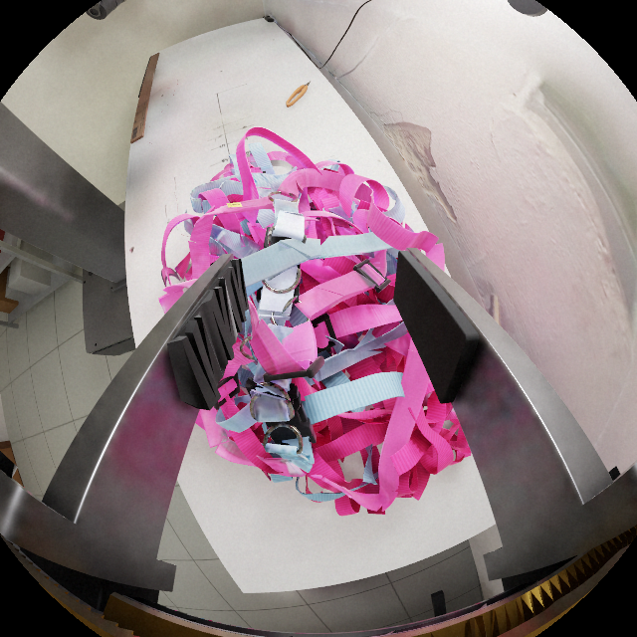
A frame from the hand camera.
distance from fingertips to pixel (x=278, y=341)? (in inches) It measures 2.0 inches.
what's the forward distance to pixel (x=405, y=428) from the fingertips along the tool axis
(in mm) Something like 23 millimeters.
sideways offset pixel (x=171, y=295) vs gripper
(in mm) Should be 99 millimeters left.
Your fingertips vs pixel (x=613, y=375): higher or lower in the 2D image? In the 2D image, the fingertips appear higher than pixel (x=613, y=375).
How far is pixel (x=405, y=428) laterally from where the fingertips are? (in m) About 0.063 meters right, I think.
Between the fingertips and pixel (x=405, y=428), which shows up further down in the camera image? In the camera image, pixel (x=405, y=428) appears further down.
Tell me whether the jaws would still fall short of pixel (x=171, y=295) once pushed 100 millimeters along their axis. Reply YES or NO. NO
